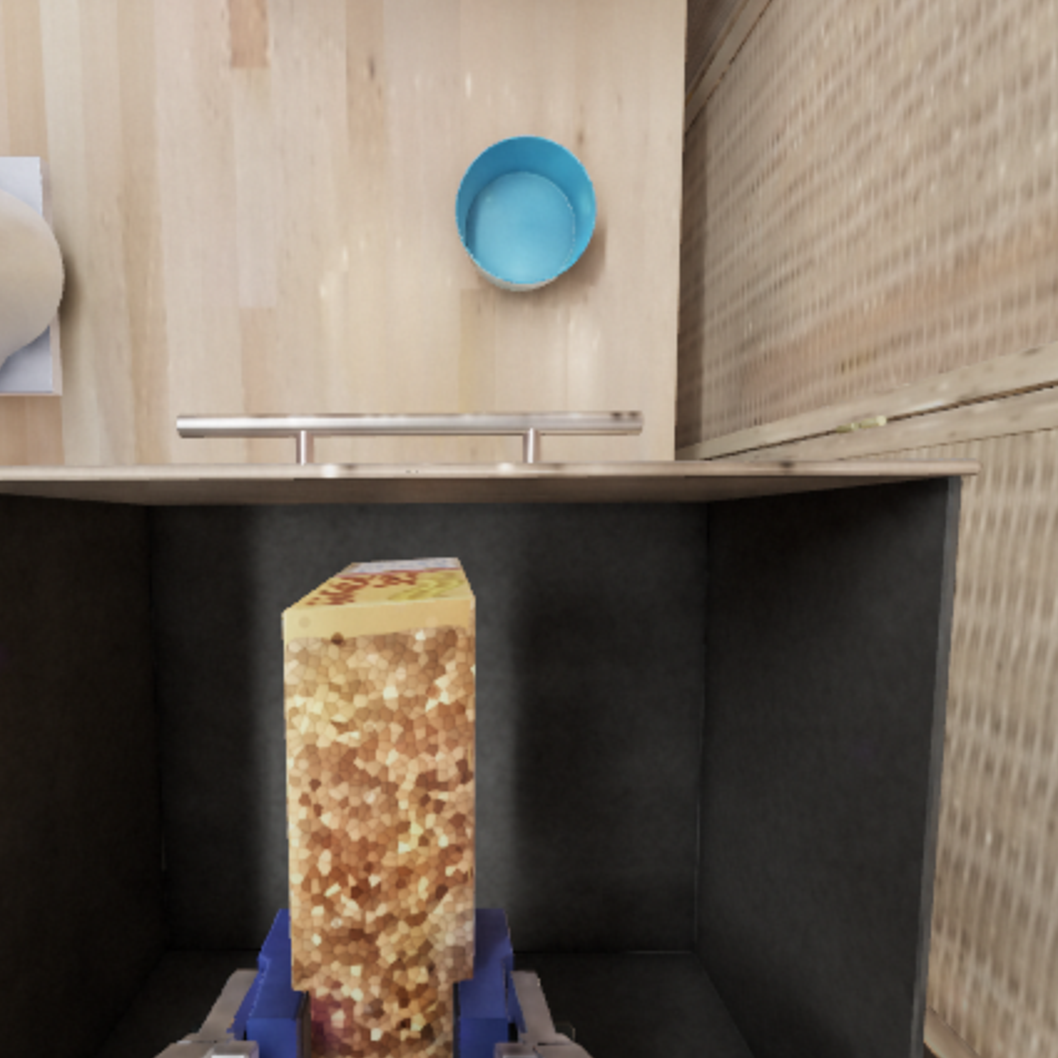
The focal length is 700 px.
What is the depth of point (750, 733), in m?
0.343
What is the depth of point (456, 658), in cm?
12.2
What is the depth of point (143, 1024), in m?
0.364
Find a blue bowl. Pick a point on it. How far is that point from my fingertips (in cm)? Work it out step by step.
Where the fingertips would meet: pixel (392, 947), depth: about 15.5 cm
Blue bowl: pixel (506, 197), depth: about 61.7 cm
Ahead = object depth - fingertip depth = 61.7 - 15.5 = 46.2 cm
Right of the fingertips: about 6.9 cm
Down from the fingertips: about -42.5 cm
Distance = sqrt(ahead^2 + right^2 + down^2) = sqrt(46.2^2 + 6.9^2 + (-42.5)^2) = 63.2 cm
